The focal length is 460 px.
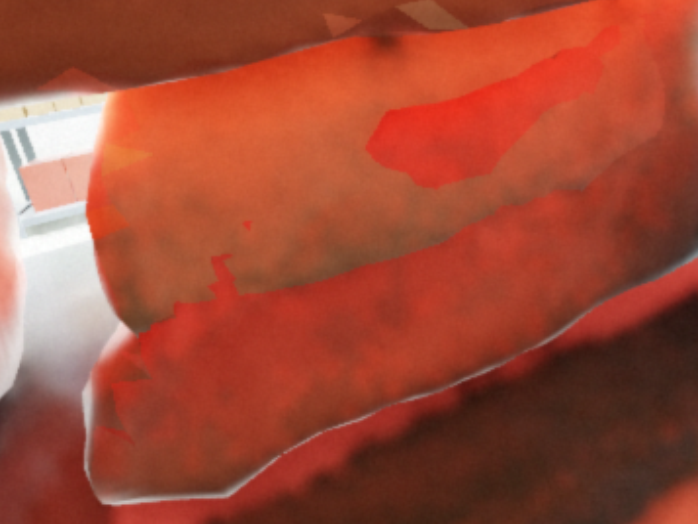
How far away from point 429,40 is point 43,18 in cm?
6.0

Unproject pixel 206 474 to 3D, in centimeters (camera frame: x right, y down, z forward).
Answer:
(-2.4, 3.5, 10.3)

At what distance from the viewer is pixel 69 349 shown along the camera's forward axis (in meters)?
0.177

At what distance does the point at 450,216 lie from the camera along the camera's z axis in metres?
0.095

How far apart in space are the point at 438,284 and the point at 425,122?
3.6cm

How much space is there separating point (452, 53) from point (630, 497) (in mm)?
85

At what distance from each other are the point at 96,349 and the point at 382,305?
113 mm

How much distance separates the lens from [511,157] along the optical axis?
9.5cm

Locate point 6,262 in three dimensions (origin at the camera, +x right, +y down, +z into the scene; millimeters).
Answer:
(-93, -5, 147)

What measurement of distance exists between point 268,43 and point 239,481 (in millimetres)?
84

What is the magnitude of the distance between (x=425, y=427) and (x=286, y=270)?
47mm

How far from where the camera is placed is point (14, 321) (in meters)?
0.156

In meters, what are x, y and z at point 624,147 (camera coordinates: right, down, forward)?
(0.069, -0.029, 0.101)

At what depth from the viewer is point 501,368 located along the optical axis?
117 mm

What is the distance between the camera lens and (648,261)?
11.8 cm

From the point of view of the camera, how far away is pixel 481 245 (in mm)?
102

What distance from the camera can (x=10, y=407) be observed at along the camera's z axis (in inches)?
6.12

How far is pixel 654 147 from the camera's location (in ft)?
0.341
